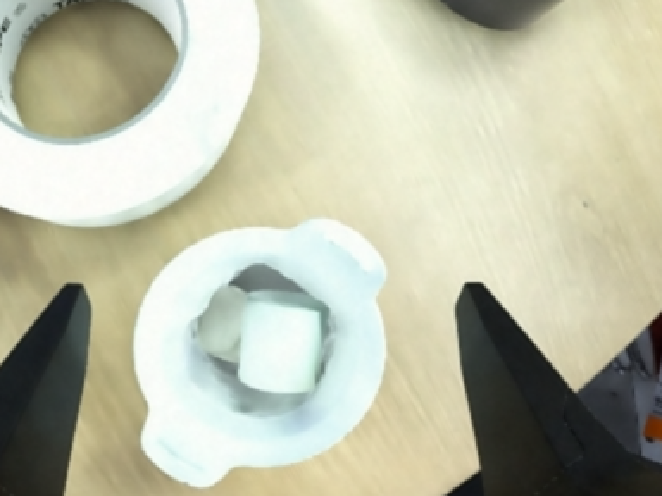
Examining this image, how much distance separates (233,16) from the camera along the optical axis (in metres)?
0.191

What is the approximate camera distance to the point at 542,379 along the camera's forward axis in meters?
0.103

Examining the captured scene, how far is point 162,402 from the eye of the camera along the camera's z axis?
0.167 metres

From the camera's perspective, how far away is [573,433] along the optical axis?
0.306 feet

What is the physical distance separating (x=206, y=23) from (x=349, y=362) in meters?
0.128

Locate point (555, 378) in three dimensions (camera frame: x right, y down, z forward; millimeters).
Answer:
(45, 26, 104)

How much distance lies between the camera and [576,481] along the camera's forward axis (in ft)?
0.277

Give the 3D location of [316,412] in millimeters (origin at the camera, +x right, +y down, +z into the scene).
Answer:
(-4, 54, 180)

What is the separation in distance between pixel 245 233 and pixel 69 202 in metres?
0.065

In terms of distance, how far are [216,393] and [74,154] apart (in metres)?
0.097

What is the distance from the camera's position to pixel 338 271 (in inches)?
6.55

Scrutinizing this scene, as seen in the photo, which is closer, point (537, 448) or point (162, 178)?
point (537, 448)

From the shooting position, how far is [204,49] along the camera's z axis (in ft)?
0.616

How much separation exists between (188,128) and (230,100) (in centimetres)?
1.8

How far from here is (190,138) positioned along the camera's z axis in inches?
7.32
